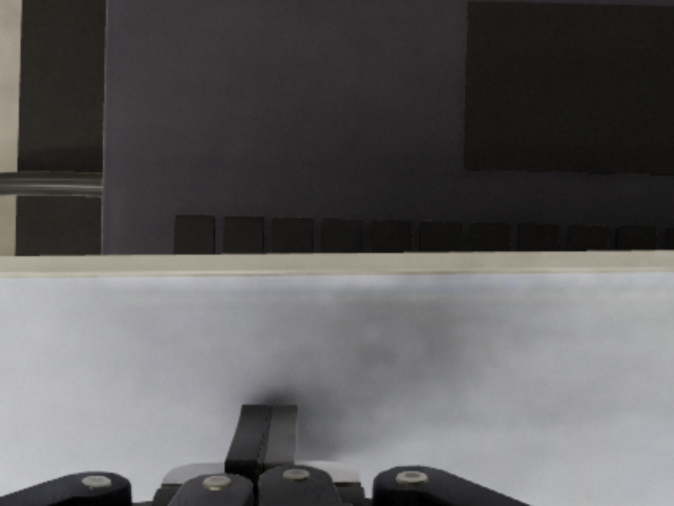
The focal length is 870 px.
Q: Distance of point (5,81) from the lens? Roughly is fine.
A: 1.30 meters.
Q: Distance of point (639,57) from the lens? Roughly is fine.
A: 0.34 meters.
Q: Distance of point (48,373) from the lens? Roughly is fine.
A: 0.18 meters.
